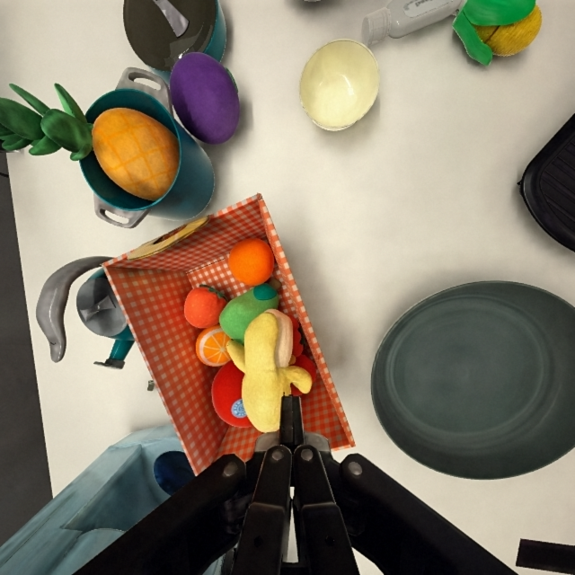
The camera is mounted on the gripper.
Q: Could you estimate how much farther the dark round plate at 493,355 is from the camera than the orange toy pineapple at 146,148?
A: 2.5 inches.
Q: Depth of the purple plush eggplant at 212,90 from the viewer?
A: 8.4 inches.
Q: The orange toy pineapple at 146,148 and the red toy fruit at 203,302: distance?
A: 6.5 inches.
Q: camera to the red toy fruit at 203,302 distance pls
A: 9.8 inches.
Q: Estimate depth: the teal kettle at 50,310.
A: 7.6 inches.
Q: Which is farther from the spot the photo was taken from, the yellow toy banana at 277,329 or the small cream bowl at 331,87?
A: The small cream bowl.
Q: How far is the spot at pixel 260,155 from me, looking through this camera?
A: 10.8 inches.
